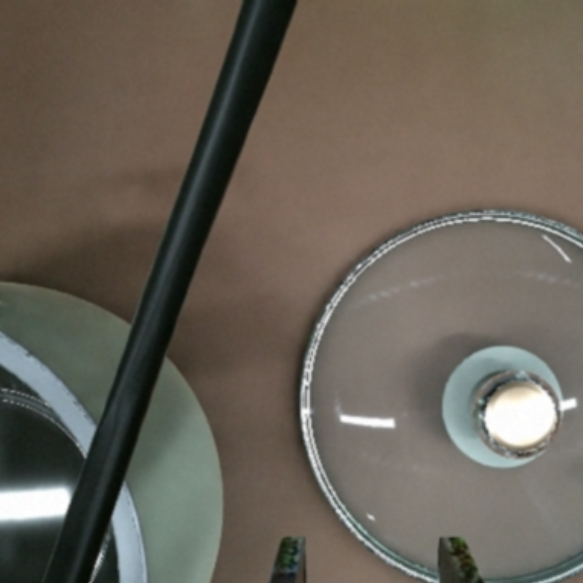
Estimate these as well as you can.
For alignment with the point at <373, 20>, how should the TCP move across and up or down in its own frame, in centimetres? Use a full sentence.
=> In the gripper's frame, pointing the fingers straight at the point at <373, 20> calls for a shift of 0.9 cm right and 25.1 cm up.
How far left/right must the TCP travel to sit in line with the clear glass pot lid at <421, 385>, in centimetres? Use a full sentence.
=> Relative to the jaws, the side-to-side position of the clear glass pot lid at <421, 385> is 3.6 cm right.
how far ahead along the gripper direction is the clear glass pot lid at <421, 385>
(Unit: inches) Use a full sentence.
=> In the pointing direction, the distance still to close between the jaws and the clear glass pot lid at <421, 385> is 6.4 in.
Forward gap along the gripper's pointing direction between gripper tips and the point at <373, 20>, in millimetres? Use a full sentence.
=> The approach depth from the fingertips to the point at <373, 20> is about 206 mm.
